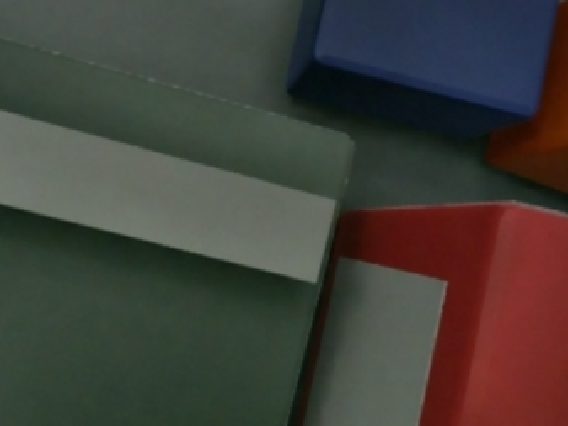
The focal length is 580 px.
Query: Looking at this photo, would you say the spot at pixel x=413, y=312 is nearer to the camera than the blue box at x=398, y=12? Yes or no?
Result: Yes.
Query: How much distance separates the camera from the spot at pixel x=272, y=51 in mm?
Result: Approx. 122 mm.
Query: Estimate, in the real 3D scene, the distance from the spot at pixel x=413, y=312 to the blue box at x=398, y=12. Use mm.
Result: Approx. 52 mm.
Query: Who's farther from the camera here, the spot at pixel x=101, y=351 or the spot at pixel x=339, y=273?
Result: The spot at pixel x=339, y=273.
